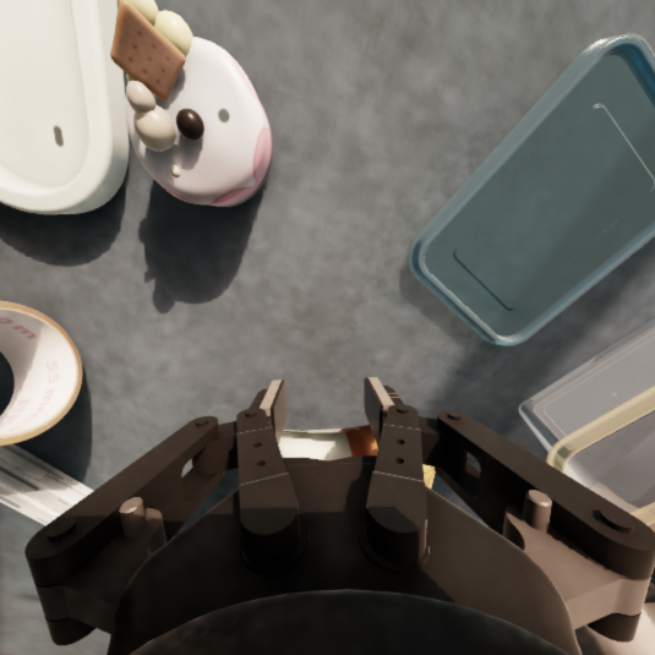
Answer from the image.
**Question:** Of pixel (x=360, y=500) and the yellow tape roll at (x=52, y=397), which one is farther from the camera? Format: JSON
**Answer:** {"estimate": "yellow tape roll at (x=52, y=397)"}

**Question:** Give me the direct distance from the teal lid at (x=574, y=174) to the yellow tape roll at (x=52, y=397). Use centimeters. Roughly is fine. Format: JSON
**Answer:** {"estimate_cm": 38}

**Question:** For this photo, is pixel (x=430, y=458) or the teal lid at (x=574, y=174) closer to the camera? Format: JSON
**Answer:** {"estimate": "pixel (x=430, y=458)"}

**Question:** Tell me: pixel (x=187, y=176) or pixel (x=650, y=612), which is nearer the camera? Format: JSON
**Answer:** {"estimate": "pixel (x=187, y=176)"}

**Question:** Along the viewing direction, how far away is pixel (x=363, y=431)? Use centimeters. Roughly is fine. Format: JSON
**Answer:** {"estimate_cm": 15}

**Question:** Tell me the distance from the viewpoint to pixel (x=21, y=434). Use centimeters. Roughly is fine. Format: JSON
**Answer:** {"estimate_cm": 15}

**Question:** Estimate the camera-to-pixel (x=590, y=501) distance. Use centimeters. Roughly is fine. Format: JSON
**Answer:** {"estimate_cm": 7}

